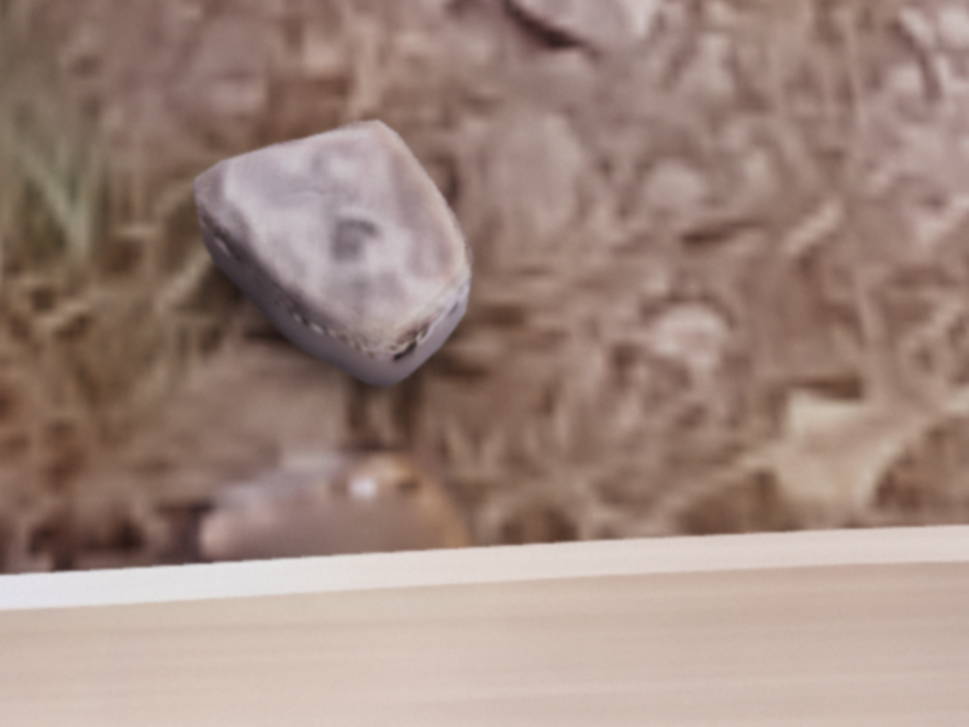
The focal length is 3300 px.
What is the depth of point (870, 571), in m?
0.46
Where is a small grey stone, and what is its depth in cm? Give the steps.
Pixel: (283, 223)
Opposite edges: (270, 147), (423, 362)
Size in the image = √((423 − 270)² + (362 − 147)²) = 264 px
Actual size ≈ 4.1 cm
Distance from the camera = focal length × actual size ÷ size in the image = 3300 × 4.1 ÷ 264 = 51.2 cm
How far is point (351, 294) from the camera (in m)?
0.50
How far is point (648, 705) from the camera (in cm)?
46.9
